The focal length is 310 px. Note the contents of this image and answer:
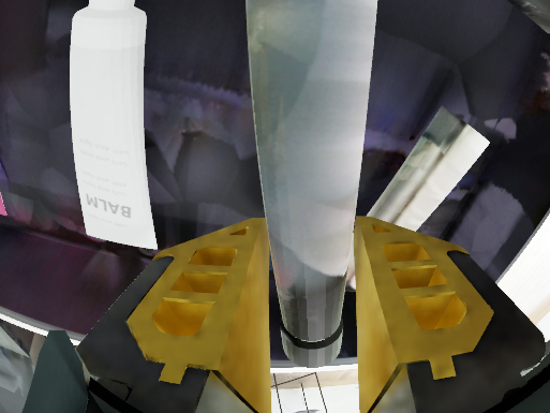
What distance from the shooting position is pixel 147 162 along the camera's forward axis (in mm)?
133

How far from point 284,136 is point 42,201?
0.15 meters

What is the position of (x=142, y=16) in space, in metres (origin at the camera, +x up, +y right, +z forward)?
(0.062, -0.048, 0.085)

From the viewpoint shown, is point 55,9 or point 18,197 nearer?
point 55,9

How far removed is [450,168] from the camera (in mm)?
117

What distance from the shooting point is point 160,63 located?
0.11 m

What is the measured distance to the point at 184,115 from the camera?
0.399ft

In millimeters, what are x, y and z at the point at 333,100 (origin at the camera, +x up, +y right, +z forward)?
(25, 13, 68)

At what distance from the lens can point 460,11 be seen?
0.10m

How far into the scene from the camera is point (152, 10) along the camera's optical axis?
95mm

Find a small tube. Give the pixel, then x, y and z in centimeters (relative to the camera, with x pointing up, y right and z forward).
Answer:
[437, 149], at (2.3, 6.8, 11.6)

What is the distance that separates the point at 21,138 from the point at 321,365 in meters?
0.18

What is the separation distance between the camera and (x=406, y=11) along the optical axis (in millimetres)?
98

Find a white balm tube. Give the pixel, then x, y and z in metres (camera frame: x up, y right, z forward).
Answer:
[118,98], at (0.036, -0.057, 0.097)

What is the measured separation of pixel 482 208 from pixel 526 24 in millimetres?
106

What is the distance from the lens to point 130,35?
0.276 feet

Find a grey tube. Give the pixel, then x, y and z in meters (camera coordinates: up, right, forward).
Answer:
(332, 21), at (0.041, 0.012, 0.060)

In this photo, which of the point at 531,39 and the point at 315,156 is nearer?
the point at 315,156

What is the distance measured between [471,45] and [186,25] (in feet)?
0.40

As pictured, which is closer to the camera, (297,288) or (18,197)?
(297,288)
